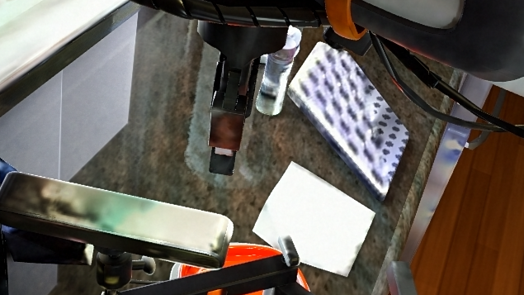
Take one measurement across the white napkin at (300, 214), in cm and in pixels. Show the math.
Physical span ≈ 16.1 cm
Edge pixels: (269, 196), (359, 248)
Span in the image = √((359 − 269)² + (248 − 196)²) = 104 px
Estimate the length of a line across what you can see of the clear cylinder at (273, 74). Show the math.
Physical span ≈ 4.3 cm
Edge pixels: (264, 72), (287, 78)
Span in the image = √((287 − 264)² + (78 − 72)²) = 24 px
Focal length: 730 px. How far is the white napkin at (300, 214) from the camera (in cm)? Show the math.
Depth = focal length × physical span / span in the image = 730 × 16.1 / 104 = 113.0 cm
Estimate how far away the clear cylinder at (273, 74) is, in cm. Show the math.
Depth = focal length × physical span / span in the image = 730 × 4.3 / 24 = 130.8 cm
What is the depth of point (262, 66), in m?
1.43
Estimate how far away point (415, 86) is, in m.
1.49
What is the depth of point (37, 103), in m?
1.20
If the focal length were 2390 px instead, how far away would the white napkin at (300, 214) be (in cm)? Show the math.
Depth = focal length × physical span / span in the image = 2390 × 16.1 / 104 = 370.0 cm
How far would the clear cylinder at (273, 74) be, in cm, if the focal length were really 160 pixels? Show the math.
Depth = focal length × physical span / span in the image = 160 × 4.3 / 24 = 28.7 cm
